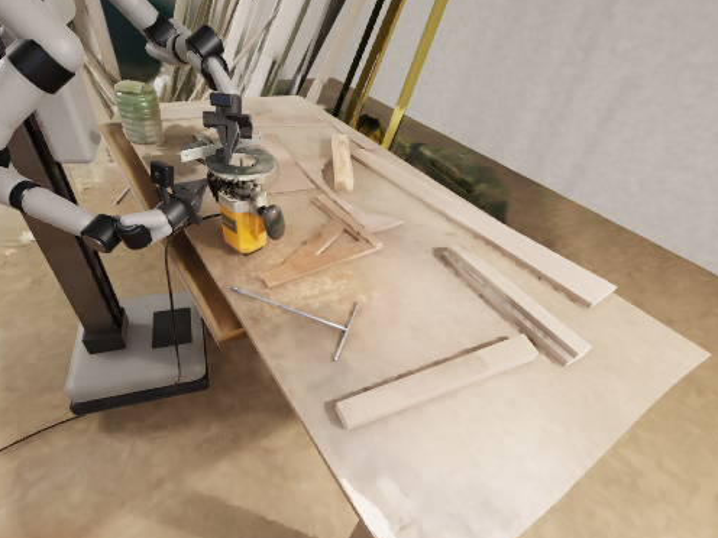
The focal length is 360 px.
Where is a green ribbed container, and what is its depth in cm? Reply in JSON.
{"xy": [132, 110], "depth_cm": 131.3}
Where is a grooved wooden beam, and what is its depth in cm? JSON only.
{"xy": [540, 330], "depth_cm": 87.5}
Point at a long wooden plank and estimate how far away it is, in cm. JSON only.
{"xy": [529, 252], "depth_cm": 112.8}
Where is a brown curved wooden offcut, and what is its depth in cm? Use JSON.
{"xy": [296, 178], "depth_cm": 133.6}
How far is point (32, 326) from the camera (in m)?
1.678
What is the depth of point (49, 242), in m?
1.059
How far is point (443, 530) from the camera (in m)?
0.563
